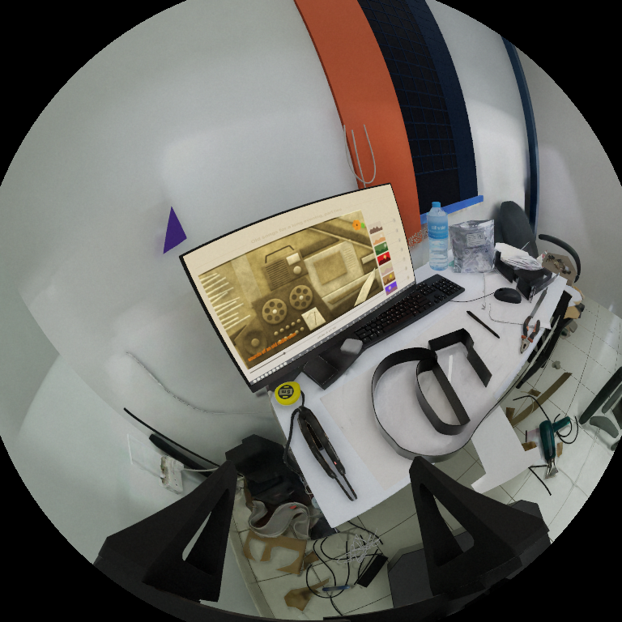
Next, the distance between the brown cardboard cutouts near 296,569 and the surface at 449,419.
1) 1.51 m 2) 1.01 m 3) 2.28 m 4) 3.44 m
2)
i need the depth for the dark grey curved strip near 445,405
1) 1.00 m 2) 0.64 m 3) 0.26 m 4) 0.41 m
4)
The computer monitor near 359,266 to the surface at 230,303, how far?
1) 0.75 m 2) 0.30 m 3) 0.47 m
2)
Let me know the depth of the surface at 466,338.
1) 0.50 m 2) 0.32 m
1)
